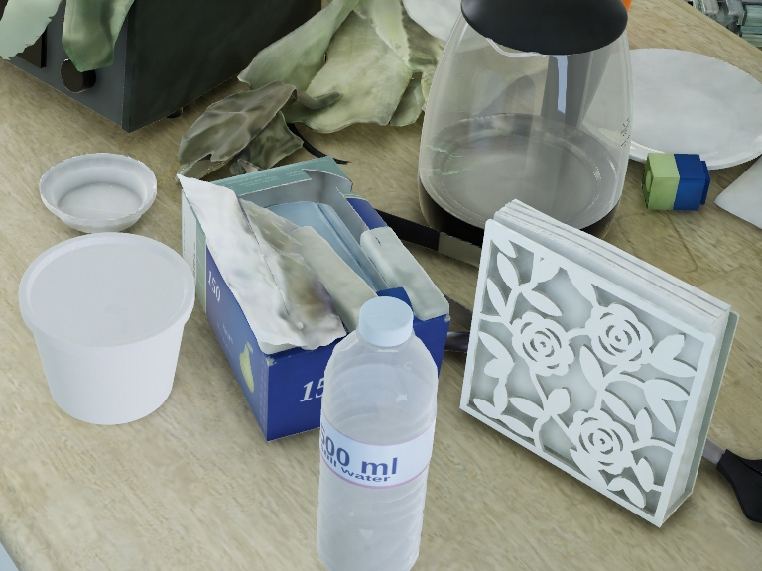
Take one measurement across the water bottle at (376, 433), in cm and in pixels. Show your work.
True size ≈ 6.3 cm
Edge pixels: (320, 431), (433, 437)
Size in the image = √((433 − 320)² + (437 − 431)²) = 113 px
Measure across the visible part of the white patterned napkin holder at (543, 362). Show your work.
True size ≈ 15.8 cm
Edge pixels: (470, 333), (710, 424)
Size in the image = √((710 − 470)² + (424 − 333)²) = 257 px
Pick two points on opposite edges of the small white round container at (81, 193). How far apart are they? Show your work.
True size ≈ 8.8 cm
Edge pixels: (40, 197), (156, 188)
Size in the image = √((156 − 40)² + (197 − 188)²) = 116 px
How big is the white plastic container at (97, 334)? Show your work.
True size ≈ 12.7 cm
Edge pixels: (84, 235), (151, 412)
Size in the image = √((151 − 84)² + (412 − 235)²) = 189 px
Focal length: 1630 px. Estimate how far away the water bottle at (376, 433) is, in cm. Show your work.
Distance = focal length × true size / size in the image = 1630 × 6.3 / 113 = 90.9 cm
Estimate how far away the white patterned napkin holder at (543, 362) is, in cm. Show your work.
Distance = focal length × true size / size in the image = 1630 × 15.8 / 257 = 100.2 cm
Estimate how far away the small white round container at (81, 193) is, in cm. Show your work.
Distance = focal length × true size / size in the image = 1630 × 8.8 / 116 = 123.7 cm
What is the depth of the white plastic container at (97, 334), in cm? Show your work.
Distance = focal length × true size / size in the image = 1630 × 12.7 / 189 = 109.5 cm
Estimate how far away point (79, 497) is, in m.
1.034
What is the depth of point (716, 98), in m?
1.365
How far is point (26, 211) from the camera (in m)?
1.253
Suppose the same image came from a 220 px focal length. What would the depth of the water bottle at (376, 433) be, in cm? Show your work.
Distance = focal length × true size / size in the image = 220 × 6.3 / 113 = 12.3 cm
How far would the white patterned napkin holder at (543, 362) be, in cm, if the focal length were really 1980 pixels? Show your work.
Distance = focal length × true size / size in the image = 1980 × 15.8 / 257 = 121.7 cm
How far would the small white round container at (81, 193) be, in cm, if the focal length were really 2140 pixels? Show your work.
Distance = focal length × true size / size in the image = 2140 × 8.8 / 116 = 162.3 cm
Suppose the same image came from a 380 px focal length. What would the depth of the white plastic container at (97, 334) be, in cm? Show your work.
Distance = focal length × true size / size in the image = 380 × 12.7 / 189 = 25.5 cm
